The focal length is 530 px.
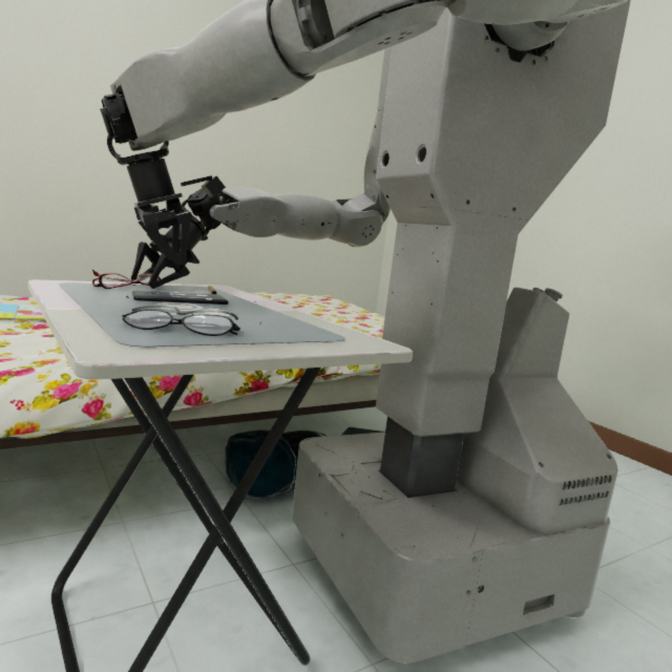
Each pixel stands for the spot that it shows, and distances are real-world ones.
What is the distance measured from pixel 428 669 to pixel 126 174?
93.32 inches

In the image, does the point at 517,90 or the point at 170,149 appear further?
the point at 170,149

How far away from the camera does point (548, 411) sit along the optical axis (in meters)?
1.07

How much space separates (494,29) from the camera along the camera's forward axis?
85.2 centimetres

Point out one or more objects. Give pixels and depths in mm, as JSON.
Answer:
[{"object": "black mobile phone", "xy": [135, 293], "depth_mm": 868}, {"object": "black framed glasses", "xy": [140, 321], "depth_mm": 650}]

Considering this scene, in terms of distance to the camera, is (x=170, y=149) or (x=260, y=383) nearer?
(x=260, y=383)

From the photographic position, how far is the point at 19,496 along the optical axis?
1.33 metres

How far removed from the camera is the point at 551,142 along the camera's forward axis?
94.7 centimetres

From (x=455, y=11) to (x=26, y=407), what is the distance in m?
0.99

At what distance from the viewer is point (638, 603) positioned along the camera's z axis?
3.867 ft

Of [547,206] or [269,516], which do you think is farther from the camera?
[547,206]

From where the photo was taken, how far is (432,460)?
103.7 cm

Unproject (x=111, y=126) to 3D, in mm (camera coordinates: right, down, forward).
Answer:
(-325, -304, 764)

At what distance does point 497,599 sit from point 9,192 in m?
2.42

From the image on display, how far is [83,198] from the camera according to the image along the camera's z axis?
2.42 metres

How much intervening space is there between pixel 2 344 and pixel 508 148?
121.2cm

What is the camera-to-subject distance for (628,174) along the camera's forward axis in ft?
6.74

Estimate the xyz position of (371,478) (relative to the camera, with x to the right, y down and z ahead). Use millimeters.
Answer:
(73, 295, 1092)
